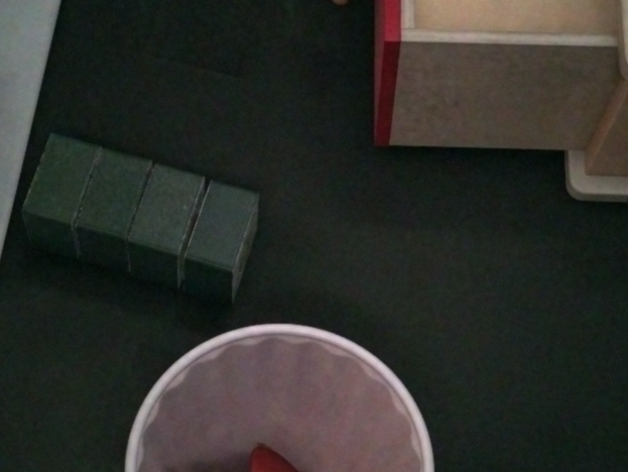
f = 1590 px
<question>I'd like the distance from the camera to the green sushi slice at 59,184. (in centimeters) No need to be exact.</question>
<answer>63</answer>
<question>The green sushi slice at 59,184 to the point at 573,295, how far in centimeters? No need to be exact.</question>
<answer>22</answer>
<question>The point at 182,241 or the point at 414,445: which one is nearer the camera?</question>
<answer>point at 414,445</answer>
